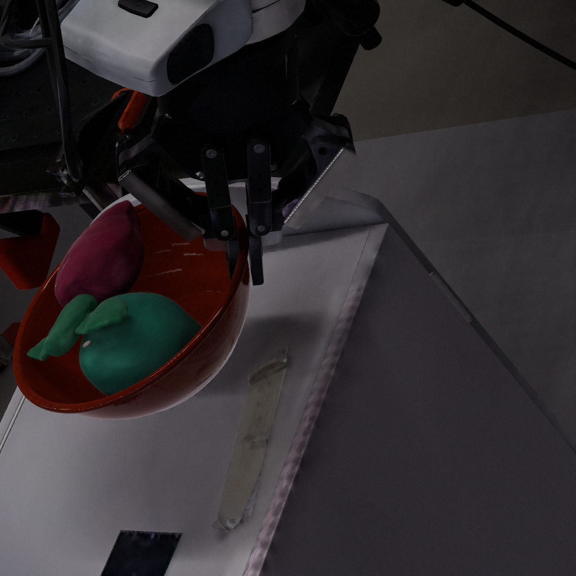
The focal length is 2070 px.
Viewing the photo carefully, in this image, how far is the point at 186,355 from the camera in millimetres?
1109

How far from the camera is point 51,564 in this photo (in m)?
1.211

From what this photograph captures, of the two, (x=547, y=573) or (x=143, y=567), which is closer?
(x=143, y=567)

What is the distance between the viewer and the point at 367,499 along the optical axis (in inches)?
46.92

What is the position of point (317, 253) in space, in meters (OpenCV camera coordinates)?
(0.018, -0.021, 1.251)

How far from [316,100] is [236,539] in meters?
0.440

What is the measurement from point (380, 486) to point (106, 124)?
1.537ft

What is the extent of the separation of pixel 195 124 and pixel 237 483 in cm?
22.1

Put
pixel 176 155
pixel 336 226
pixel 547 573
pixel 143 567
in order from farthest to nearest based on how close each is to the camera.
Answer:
1. pixel 547 573
2. pixel 336 226
3. pixel 143 567
4. pixel 176 155

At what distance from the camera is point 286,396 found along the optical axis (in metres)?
1.189

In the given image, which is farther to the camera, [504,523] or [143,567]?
[504,523]

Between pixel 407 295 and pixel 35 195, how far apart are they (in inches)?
18.25

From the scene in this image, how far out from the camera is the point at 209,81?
1034mm

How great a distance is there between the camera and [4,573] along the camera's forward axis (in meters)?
1.228

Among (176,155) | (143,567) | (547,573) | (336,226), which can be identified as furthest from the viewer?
(547,573)

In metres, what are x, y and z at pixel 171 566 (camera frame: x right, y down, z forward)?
(-0.065, 0.155, 1.154)

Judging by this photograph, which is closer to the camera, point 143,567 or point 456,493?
point 143,567

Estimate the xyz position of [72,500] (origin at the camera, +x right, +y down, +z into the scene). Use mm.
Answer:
(-129, 127, 1236)

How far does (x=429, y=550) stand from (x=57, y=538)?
22.1 centimetres

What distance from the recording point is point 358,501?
46.65 inches

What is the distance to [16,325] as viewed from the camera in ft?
9.436

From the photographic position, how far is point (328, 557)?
115.8 cm

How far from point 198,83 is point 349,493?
27.2cm
